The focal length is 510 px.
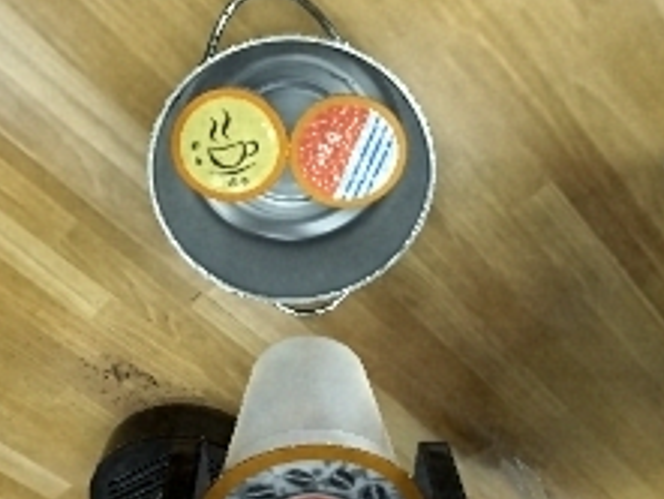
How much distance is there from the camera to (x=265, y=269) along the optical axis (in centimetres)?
25.8

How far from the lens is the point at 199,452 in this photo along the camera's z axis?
0.376 feet

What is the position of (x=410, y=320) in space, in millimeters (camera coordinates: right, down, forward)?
(45, 41, 323)

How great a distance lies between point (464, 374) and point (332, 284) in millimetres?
147

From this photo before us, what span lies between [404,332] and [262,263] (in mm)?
112

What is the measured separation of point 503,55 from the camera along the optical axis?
0.247 m

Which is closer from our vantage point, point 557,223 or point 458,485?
point 458,485

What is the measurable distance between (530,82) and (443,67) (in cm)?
4.4

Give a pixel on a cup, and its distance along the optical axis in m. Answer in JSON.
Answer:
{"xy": [250, 142], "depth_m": 0.212}

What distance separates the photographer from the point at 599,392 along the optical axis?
36.3 cm

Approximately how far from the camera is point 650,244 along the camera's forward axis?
1.007ft

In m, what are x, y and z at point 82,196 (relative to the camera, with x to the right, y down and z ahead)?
(-0.138, -0.030, 0.267)

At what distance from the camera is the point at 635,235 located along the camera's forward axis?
303mm

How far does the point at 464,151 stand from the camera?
0.270 meters

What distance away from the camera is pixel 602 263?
311 mm

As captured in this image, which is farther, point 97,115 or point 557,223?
point 557,223

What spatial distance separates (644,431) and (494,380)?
12.1 centimetres
